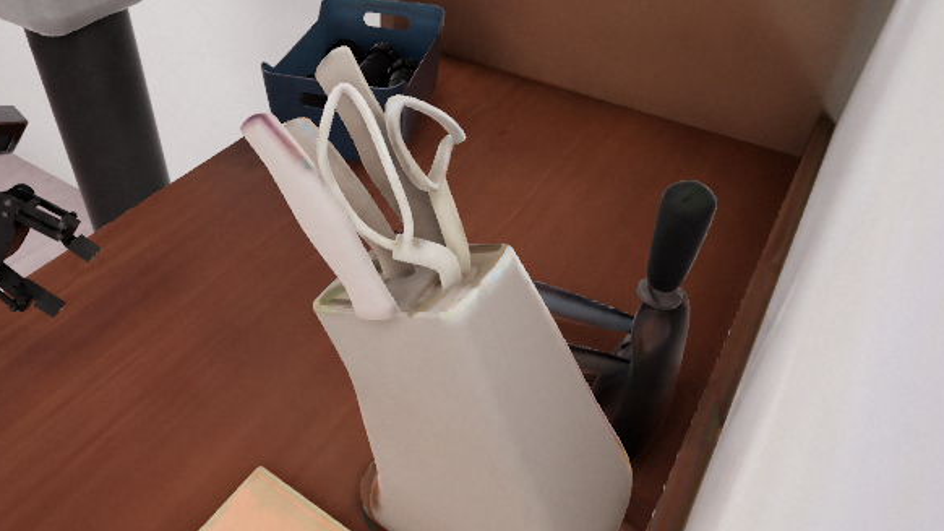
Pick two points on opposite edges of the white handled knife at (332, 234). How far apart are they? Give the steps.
Physical span: about 12.5 cm
Edge pixels: (256, 113), (385, 318)
Apparent span = sqrt((385 - 256)^2 + (318 - 113)^2) = 242 px
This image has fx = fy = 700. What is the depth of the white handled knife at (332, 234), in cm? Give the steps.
Distance from the camera = focal length * physical span / apparent span = 700 * 12.5 / 242 = 36.2 cm
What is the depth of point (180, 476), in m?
0.519
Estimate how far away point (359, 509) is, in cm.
49.6
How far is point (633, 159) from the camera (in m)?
0.826
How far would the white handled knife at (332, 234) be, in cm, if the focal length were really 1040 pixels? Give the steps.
Distance from the camera = focal length * physical span / apparent span = 1040 * 12.5 / 242 = 53.7 cm
